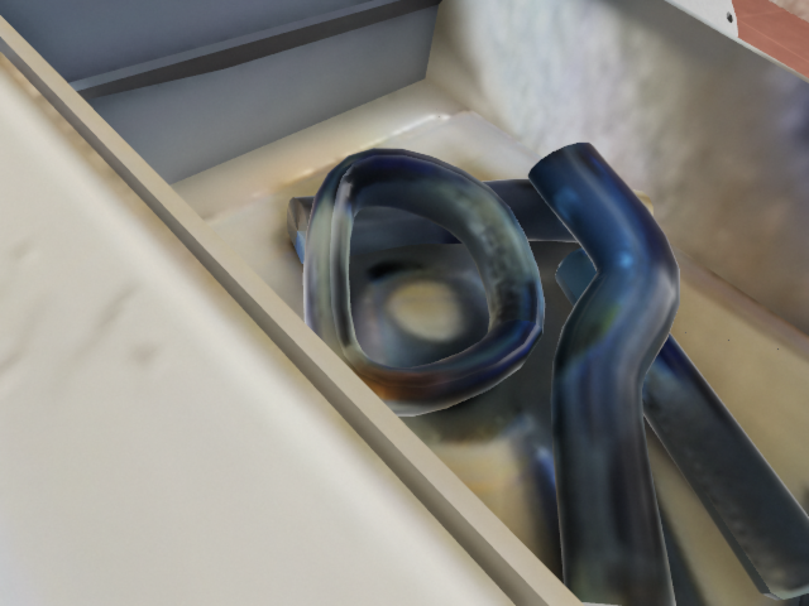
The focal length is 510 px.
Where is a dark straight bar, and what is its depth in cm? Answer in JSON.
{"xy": [699, 419], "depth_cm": 11.8}
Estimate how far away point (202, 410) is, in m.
0.071
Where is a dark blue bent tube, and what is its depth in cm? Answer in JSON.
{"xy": [642, 273], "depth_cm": 11.8}
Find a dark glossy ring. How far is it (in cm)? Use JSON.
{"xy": [478, 369], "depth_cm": 10.8}
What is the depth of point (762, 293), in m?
0.163
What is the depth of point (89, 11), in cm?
11.3
